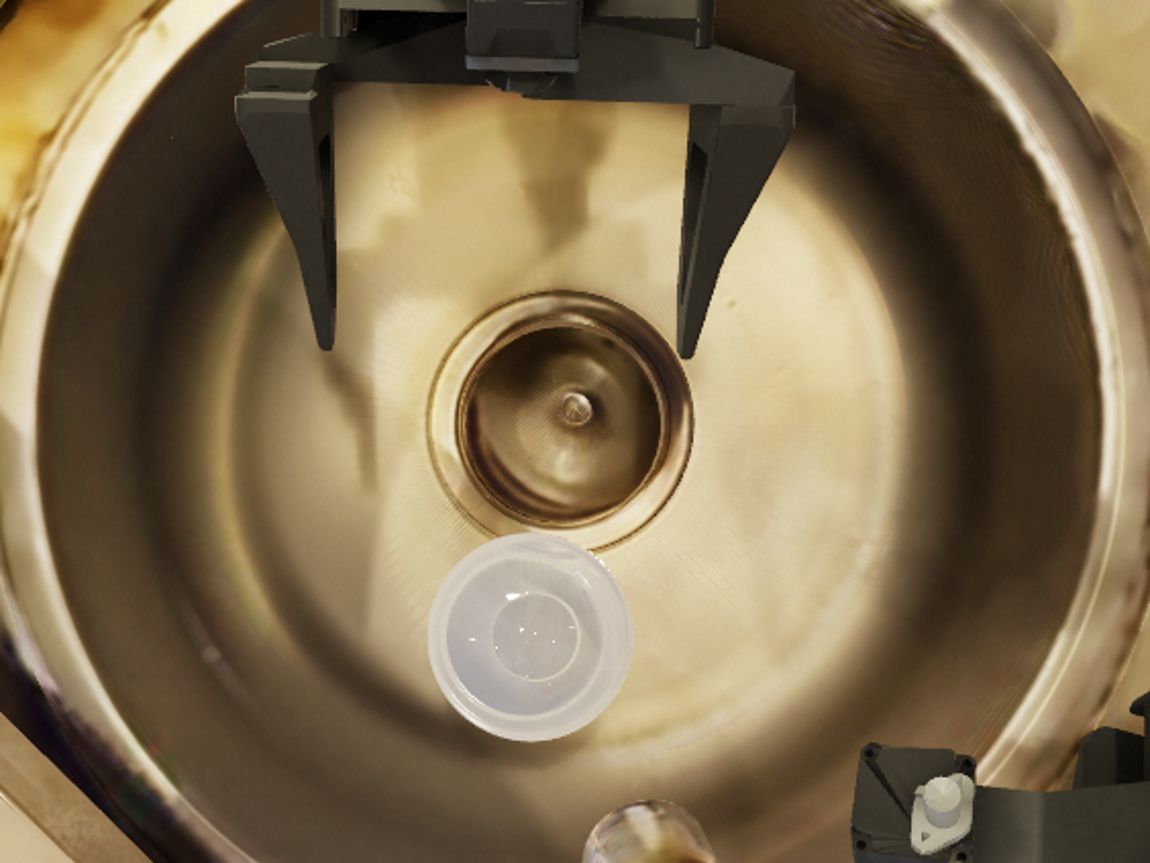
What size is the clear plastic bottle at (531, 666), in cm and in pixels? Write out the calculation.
Physical span ≈ 6.7 cm
Opposite edges: (531, 532), (531, 740)
Span in pixels = 740 − 532 = 208 px
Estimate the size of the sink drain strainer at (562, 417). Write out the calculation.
Physical span ≈ 8.3 cm
Opposite edges: (562, 326), (562, 522)
Span in pixels = 522 − 326 = 196 px
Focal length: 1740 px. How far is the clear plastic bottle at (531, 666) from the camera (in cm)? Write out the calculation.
Depth = focal length × physical span ÷ span in pixels = 1740 × 6.7 ÷ 208 = 56.0 cm
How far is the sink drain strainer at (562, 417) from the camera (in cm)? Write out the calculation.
Depth = focal length × physical span ÷ span in pixels = 1740 × 8.3 ÷ 196 = 73.7 cm
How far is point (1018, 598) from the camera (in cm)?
62.8
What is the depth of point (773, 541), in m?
0.730
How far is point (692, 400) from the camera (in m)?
0.736
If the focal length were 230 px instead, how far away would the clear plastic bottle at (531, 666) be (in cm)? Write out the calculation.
Depth = focal length × physical span ÷ span in pixels = 230 × 6.7 ÷ 208 = 7.4 cm
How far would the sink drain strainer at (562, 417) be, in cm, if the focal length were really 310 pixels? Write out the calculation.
Depth = focal length × physical span ÷ span in pixels = 310 × 8.3 ÷ 196 = 13.1 cm
